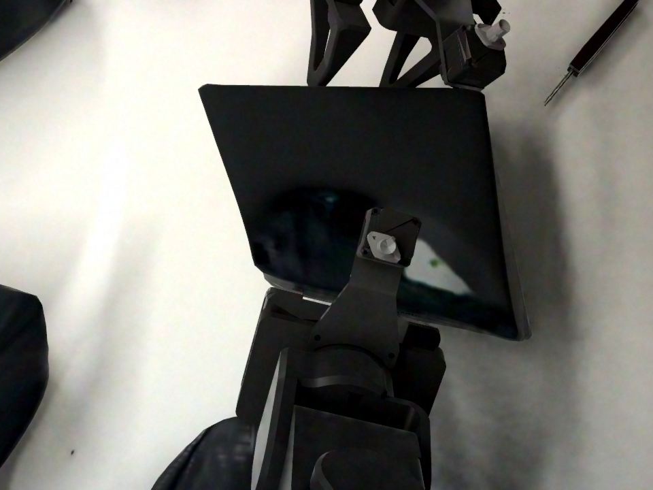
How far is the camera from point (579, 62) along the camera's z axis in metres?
0.652

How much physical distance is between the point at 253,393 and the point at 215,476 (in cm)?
9.0

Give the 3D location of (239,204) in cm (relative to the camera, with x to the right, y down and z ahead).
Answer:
(-5.1, -2.4, 54.4)

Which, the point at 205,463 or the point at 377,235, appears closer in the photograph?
the point at 377,235

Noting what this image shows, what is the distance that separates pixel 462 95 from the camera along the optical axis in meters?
0.578

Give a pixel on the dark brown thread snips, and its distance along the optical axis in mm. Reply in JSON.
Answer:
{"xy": [595, 45], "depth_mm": 652}

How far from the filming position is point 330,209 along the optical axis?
0.546m

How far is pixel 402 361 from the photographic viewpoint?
0.487 m

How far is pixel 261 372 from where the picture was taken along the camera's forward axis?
490 mm

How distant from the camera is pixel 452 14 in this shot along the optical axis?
0.510 meters

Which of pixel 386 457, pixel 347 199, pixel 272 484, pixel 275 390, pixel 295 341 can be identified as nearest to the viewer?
pixel 386 457

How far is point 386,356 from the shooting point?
1.582 ft

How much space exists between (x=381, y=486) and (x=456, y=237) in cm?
22.8

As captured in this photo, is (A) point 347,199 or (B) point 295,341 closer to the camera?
(B) point 295,341

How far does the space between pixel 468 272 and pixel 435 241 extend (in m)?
0.027

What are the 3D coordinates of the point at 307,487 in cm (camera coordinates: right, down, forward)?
(-0.7, 9.3, 35.5)

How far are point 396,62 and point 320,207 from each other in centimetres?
12.9

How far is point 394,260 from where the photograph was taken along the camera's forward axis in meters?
0.447
